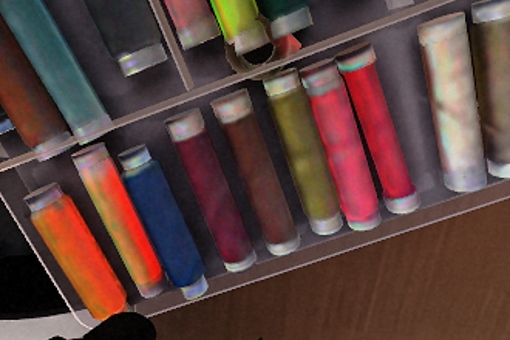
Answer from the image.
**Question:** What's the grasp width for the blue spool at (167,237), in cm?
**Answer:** 1.5 cm.

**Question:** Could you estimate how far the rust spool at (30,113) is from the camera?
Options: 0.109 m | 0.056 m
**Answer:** 0.109 m

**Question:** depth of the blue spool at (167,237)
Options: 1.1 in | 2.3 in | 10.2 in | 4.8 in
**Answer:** 4.8 in

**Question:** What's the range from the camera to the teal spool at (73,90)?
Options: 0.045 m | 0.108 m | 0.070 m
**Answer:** 0.108 m

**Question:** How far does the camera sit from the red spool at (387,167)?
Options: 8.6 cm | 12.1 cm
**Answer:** 12.1 cm

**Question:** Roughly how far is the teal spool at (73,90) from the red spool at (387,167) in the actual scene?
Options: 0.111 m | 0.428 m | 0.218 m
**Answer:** 0.111 m

